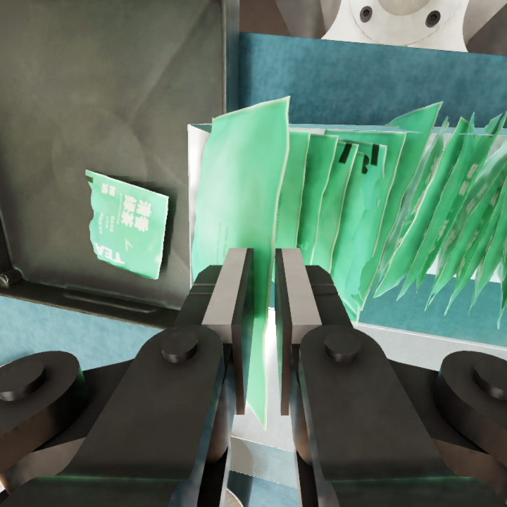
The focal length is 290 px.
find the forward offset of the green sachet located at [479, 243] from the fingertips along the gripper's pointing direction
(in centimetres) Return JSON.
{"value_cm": 5.9}
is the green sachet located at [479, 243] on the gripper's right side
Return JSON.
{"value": true}
